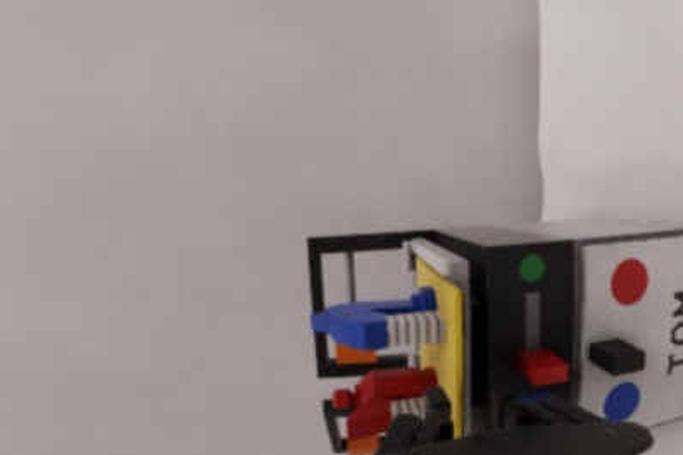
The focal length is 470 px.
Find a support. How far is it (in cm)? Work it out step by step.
Pixel: (428, 328)
Edge pixels: (388, 330), (446, 326)
Apparent span = √((446 - 388)² + (330 - 326)²) = 58 px
Physical span ≈ 2.8 cm
Distance from the camera = focal length · physical span / apparent span = 470 · 2.8 / 58 = 22.7 cm
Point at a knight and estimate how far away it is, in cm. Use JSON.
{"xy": [368, 321], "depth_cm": 22.4}
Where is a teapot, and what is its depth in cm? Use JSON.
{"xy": [380, 388], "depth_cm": 24.7}
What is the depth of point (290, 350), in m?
0.61
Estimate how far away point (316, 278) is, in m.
0.39
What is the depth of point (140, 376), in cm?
63.4
